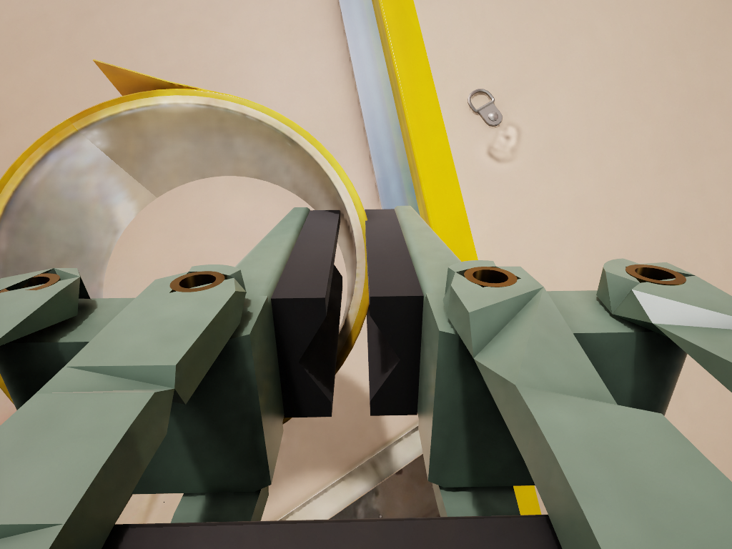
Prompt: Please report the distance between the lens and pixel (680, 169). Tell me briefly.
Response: Looks like 18.7 cm.

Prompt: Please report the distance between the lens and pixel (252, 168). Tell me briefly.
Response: Looks like 12.4 cm.

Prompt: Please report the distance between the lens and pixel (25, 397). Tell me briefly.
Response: Looks like 4.6 cm.

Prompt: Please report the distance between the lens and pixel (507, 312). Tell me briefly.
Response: Looks like 4.1 cm.

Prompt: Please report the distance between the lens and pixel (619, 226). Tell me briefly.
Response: Looks like 18.1 cm.

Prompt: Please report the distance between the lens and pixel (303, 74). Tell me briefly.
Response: Looks like 22.4 cm.

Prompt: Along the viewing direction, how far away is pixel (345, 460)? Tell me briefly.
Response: About 18.4 cm from the camera.

